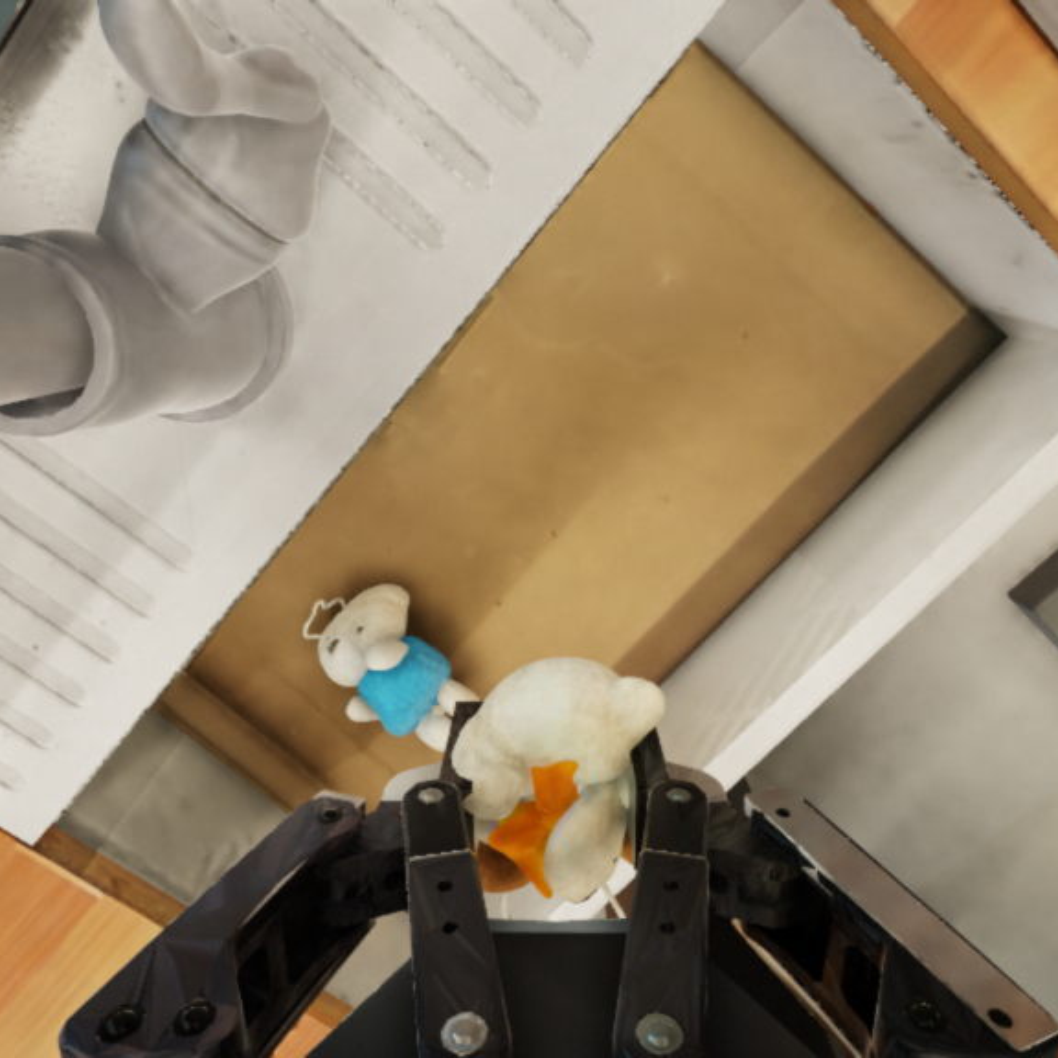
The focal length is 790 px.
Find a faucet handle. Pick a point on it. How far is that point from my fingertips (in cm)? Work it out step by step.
Where the fingertips would meet: pixel (553, 733), depth ≈ 20.3 cm
Faucet handle: pixel (250, 131), depth ≈ 13.5 cm
Ahead = object depth − fingertip depth = 13.5 − 20.3 = -6.8 cm
Right of the fingertips ≈ -5.3 cm
Down from the fingertips ≈ -12.1 cm
Total distance = √(ahead² + right² + down²) = √((-6.8)² + (-5.3)² + (-12.1)²) = 14.9 cm
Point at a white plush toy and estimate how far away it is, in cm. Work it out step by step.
Pixel: (537, 754)
Opposite edges: (529, 883), (572, 657)
Size in pixels = √((572 − 529)² + (883 − 657)²) = 230 px
Real size ≈ 5.5 cm
Depth = focal length × real size ÷ size in pixels = 790 × 5.5 ÷ 230 = 18.9 cm
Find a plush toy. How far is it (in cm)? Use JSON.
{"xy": [390, 669], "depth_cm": 30.0}
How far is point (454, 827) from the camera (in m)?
0.146
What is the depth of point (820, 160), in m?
0.274
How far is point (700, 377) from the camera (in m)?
0.295
